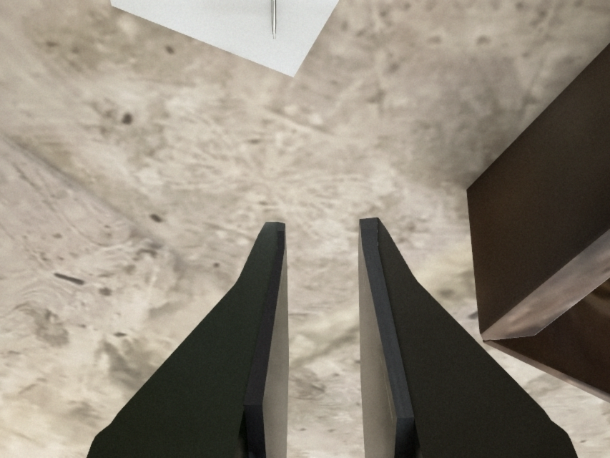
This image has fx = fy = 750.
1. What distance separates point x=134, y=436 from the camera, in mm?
111 mm
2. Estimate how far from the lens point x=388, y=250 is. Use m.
0.158 m
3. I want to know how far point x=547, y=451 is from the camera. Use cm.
10.7 cm
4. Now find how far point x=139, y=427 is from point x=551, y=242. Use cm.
25.3 cm
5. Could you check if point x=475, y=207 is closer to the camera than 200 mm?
no
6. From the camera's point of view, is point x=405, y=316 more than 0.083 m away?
yes
